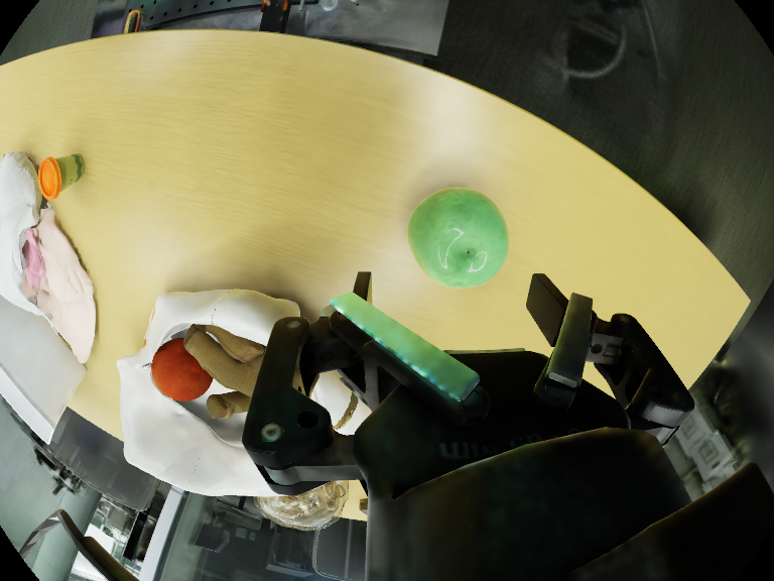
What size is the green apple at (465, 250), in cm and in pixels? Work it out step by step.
True size ≈ 7.9 cm
Edges: (436, 191), (482, 284)
Apparent size = √((482 - 436)² + (284 - 191)²) = 104 px
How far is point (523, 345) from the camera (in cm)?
35.0
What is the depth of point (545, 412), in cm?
7.2
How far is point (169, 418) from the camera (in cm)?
33.6
